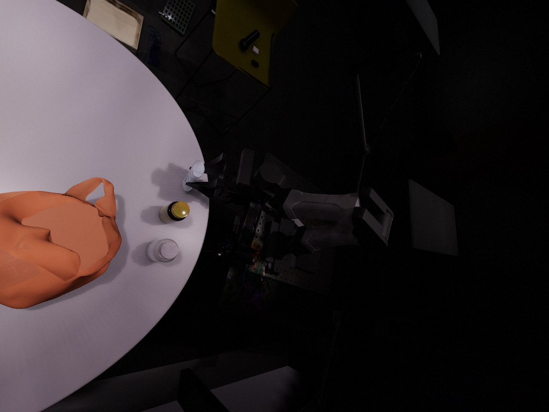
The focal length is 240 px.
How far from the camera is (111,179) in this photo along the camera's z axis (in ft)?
1.913

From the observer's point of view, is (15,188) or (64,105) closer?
(15,188)

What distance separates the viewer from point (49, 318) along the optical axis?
47.9 centimetres

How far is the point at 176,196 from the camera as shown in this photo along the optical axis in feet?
2.226

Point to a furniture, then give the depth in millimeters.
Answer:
(268,23), 1466 millimeters

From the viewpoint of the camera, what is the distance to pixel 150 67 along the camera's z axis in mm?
1701

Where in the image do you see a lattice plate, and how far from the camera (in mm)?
(172, 9), 1830 mm

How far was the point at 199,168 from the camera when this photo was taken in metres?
0.584

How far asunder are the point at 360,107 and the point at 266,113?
177.4 centimetres

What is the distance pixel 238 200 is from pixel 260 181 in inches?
13.33

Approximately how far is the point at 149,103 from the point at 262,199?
1.369ft

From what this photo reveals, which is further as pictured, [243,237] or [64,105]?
[243,237]

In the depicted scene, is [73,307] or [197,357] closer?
[73,307]

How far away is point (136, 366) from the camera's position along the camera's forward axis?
144.0 cm

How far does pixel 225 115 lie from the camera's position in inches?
81.15

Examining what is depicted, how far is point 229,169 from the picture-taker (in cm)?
58.4

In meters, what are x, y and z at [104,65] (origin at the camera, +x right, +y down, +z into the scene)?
(-0.435, -0.359, 0.611)

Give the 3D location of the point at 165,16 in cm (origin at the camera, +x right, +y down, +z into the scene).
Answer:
(-81.7, -141.6, 178.5)

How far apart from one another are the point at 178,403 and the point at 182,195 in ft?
5.139
